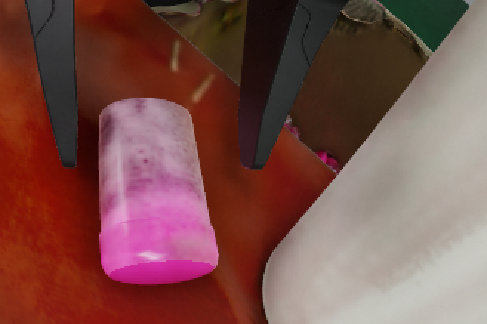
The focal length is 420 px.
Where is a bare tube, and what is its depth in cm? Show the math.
Position in the image: (151, 157)
Edge pixels: (99, 190), (204, 190)
Apparent span = 204 - 99 = 105 px
True span ~ 3.5 cm
Distance = focal length * true span / apparent span = 420 * 3.5 / 105 = 14.0 cm
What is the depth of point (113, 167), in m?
0.127
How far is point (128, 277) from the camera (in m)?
0.117
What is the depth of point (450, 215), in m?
0.071
